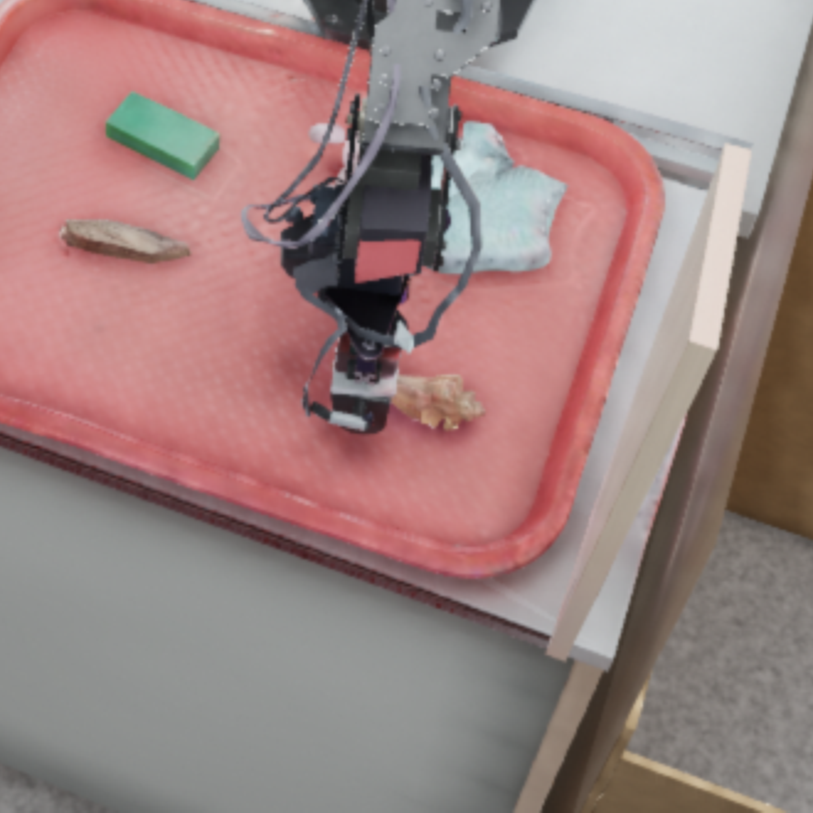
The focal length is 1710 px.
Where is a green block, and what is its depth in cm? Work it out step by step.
Pixel: (158, 141)
Edges: (114, 111), (211, 159)
Size in pixels = √((211 − 114)² + (159 − 111)²) = 108 px
Physical size ≈ 6.4 cm
Depth = focal length × physical size ÷ size in pixels = 1710 × 6.4 ÷ 108 = 101.3 cm
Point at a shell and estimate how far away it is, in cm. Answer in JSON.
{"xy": [432, 395], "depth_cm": 86.4}
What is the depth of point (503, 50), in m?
1.07
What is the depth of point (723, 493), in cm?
69.4
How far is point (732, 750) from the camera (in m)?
1.53
